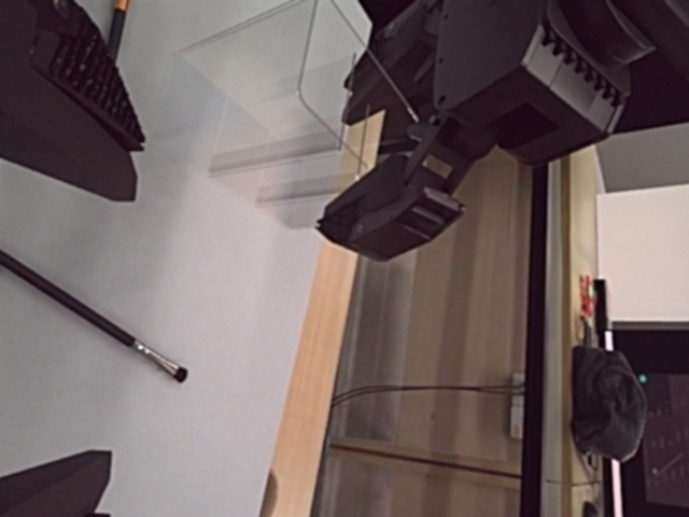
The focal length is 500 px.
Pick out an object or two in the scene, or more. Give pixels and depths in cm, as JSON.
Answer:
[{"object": "black makeup brush", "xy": [15, 265], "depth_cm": 25.8}]

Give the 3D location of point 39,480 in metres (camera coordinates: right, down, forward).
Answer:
(-0.078, 0.057, 0.128)

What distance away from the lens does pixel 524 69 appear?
0.17 meters

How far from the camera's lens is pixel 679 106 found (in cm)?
111.7

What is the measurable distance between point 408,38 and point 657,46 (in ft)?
0.40

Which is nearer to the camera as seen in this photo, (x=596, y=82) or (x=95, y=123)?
(x=95, y=123)

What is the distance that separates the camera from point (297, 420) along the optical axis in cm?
49.1

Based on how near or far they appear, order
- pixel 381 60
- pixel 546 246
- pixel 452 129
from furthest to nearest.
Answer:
1. pixel 546 246
2. pixel 381 60
3. pixel 452 129

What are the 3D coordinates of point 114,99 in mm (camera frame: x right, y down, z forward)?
(-66, -46, 145)

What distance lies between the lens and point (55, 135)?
0.397 feet

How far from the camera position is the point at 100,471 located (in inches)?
5.99

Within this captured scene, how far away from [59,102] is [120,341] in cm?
21.7

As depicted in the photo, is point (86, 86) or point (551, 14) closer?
point (86, 86)

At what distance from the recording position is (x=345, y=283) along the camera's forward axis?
58.0cm

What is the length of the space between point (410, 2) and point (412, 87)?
175.4cm

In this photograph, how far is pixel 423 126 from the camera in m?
0.23

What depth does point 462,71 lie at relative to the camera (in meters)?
0.19

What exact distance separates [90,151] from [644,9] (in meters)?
0.17
